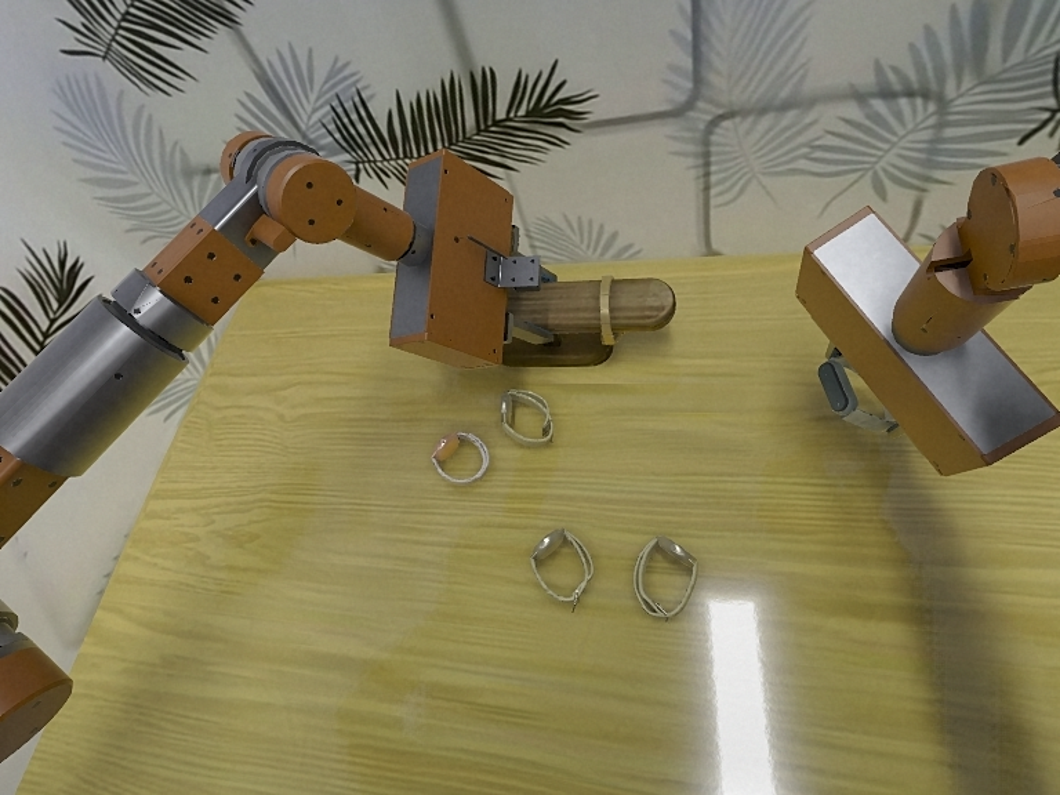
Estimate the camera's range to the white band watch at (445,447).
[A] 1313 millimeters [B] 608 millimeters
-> [B] 608 millimeters
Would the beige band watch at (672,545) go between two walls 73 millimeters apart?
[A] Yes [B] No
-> [A] Yes
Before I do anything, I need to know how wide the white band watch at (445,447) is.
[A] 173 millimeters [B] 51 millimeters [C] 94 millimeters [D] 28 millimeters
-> [B] 51 millimeters
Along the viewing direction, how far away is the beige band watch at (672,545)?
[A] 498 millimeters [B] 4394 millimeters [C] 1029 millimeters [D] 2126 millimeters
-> [A] 498 millimeters
